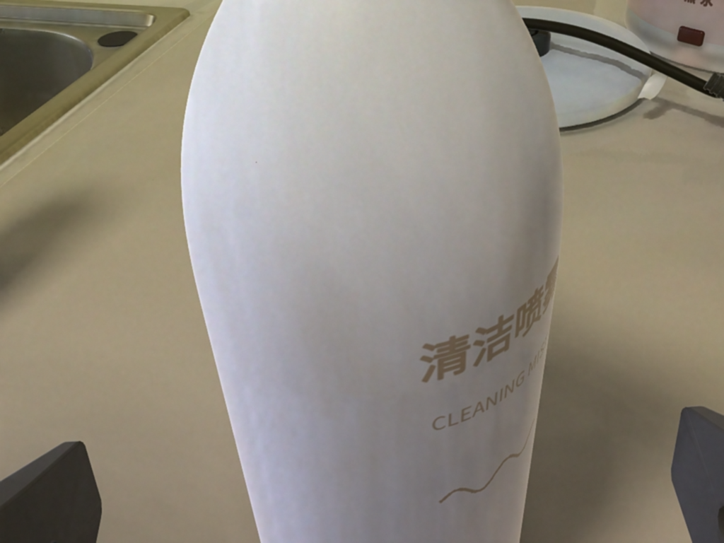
How far away from the viewer does the black power cord near (709, 86) sit?
Answer:
~37.9 cm
How far away from the viewer does the surface at (508, 307) sit?
Answer:
~11.8 cm
How far away from the viewer does the surface at (22, 540) sit?
Answer:
~9.1 cm
How far away from the viewer does the surface at (288, 224) sit?
Answer:
~10.5 cm
How far away from the viewer does the surface at (72, 323) sit?
Answer:
~30.4 cm
